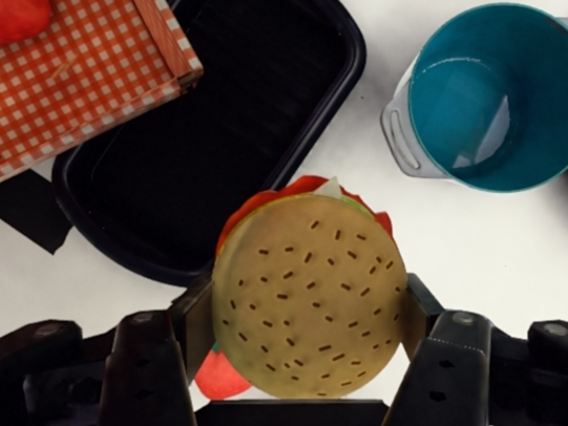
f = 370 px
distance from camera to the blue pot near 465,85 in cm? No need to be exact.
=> 27 centimeters.
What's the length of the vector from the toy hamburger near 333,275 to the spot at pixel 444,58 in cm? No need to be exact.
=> 24 centimeters.
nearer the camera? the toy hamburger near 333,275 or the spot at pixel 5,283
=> The toy hamburger near 333,275.
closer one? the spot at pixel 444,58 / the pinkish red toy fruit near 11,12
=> The pinkish red toy fruit near 11,12.
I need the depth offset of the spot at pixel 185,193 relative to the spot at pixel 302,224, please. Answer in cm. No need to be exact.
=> 20 centimeters.
